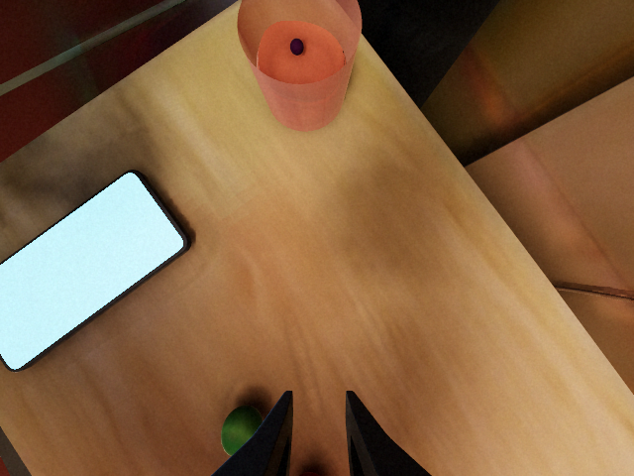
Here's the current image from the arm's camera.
Question: left or right of the gripper, the phone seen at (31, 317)?
(A) right (B) left
Answer: B

Question: left or right of the gripper, point (350, 313)?
(A) right (B) left
Answer: A

Question: left or right of the gripper, point (431, 252)?
(A) left (B) right
Answer: B

Question: Tell me how much farther the gripper must advance to line up with the phone.
(A) 0.051 metres (B) 0.079 metres (C) 0.122 metres
Answer: B

Question: Suppose you drive the end effector forward by 0.03 metres. Would you still come up short of point (327, 450)?
(A) No (B) Yes
Answer: B

Question: how far do the fingers have to go forward to get to point (350, 313)
(A) 0.125 metres (B) 0.087 metres (C) 0.180 metres (D) 0.258 metres
Answer: B

Question: Does the hand have to go higher or lower in its camera image to point at point (327, 450)?
(A) up (B) down
Answer: B

Question: How much approach distance remains between the fingertips and point (431, 252)?
(A) 0.025 metres (B) 0.049 metres (C) 0.097 metres
Answer: C

